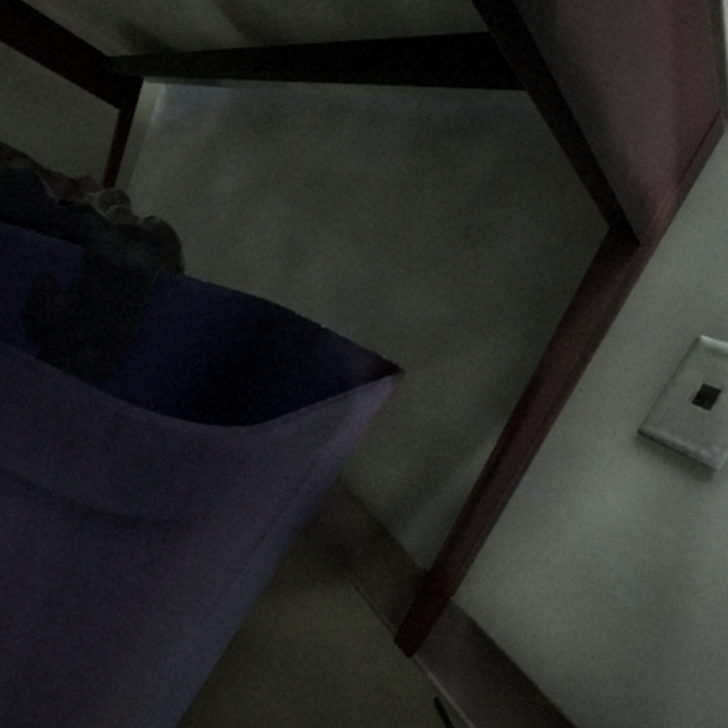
Comparing pixel (291, 169) with pixel (455, 410), the object at greater depth is pixel (291, 169).
Out of pixel (129, 512) and pixel (385, 414), the one further from the camera is pixel (385, 414).
From pixel (498, 305) to pixel (384, 95) it is 44.5 cm.
